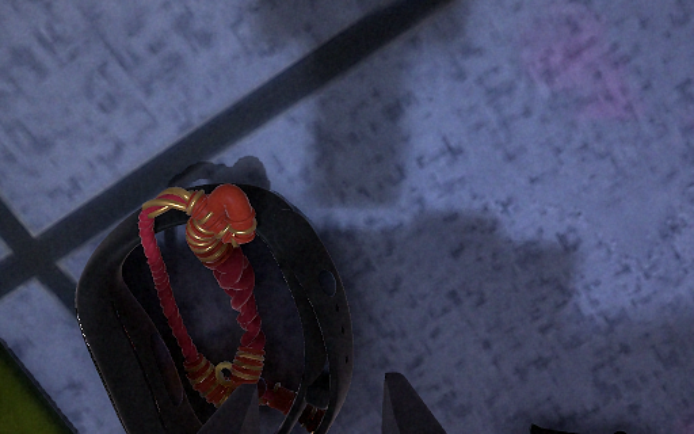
Is the point at (x=145, y=87) in excess of 7 cm from the lens? True or false? -> true
So is the point at (x=534, y=300) further from the camera than 8 cm, would you say? True or false? -> true
For this image, determine the depth of the point at (x=227, y=277). -> about 13.2 cm
If I drew a straight line from the point at (x=572, y=239) to the point at (x=227, y=277), how long would it be? -> about 7.9 cm
Tell me how far into the scene the point at (x=26, y=72) sits, measured from the camera. -> about 13.2 cm
depth from camera for the point at (x=465, y=219) -> about 14.4 cm
What depth would a depth sensor at the camera report for the point at (x=119, y=383)? -> about 13.3 cm
Need depth of the point at (x=572, y=239) from the camera. -> about 14.6 cm
